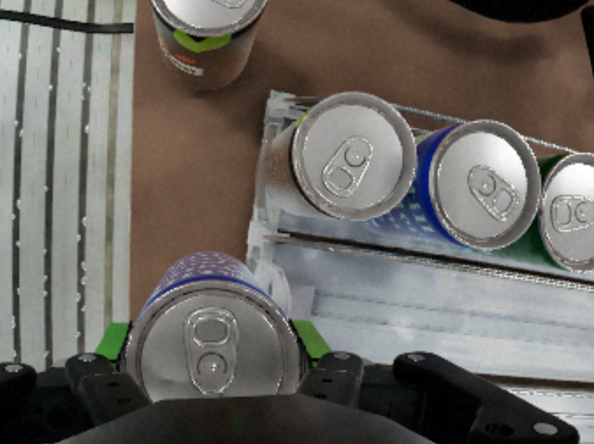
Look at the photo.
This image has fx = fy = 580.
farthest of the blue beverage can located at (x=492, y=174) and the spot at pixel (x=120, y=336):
the blue beverage can located at (x=492, y=174)
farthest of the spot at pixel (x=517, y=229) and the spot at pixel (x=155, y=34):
the spot at pixel (x=155, y=34)
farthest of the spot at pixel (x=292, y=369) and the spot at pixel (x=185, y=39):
the spot at pixel (x=185, y=39)
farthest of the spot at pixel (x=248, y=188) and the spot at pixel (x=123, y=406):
the spot at pixel (x=248, y=188)
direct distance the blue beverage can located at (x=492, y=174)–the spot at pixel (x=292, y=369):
11.9 cm
